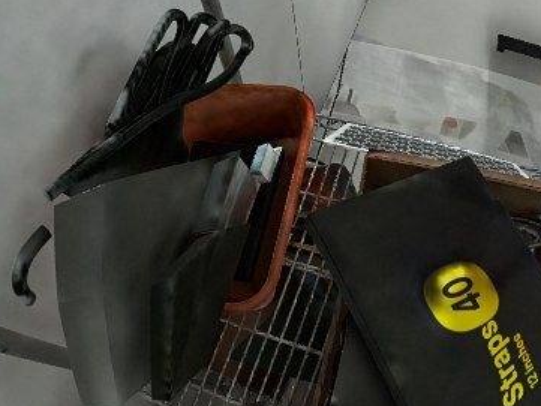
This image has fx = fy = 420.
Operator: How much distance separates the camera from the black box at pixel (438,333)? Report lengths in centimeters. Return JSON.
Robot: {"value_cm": 27.5}
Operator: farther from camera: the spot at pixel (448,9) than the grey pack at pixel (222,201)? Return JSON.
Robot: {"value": true}
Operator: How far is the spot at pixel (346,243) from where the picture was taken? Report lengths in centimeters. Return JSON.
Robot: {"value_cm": 30.4}
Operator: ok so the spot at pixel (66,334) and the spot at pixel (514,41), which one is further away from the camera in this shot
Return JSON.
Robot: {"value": "spot at pixel (514,41)"}
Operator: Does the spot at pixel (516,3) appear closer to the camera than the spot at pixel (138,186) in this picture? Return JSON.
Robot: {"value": false}
